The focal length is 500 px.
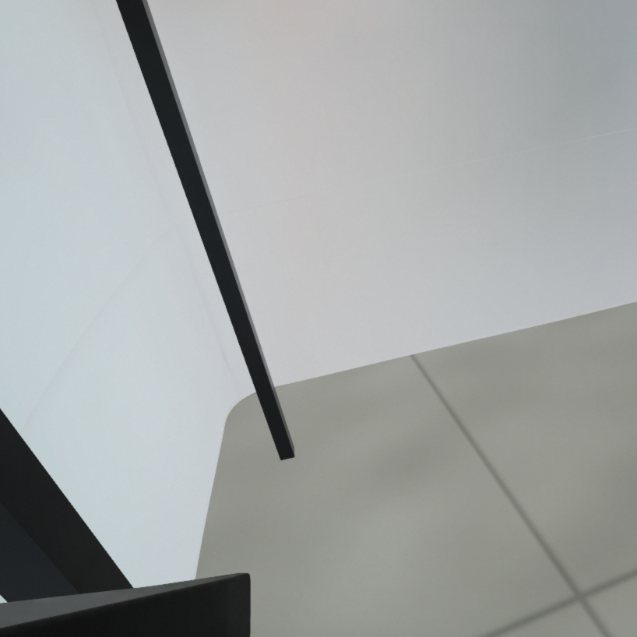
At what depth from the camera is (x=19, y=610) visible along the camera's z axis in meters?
0.050

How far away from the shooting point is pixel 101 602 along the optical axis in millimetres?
55

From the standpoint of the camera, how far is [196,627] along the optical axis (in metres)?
0.073

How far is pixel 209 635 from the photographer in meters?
0.077

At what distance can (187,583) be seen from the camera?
77mm

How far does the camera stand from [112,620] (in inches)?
2.09

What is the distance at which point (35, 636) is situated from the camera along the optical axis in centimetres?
4.3
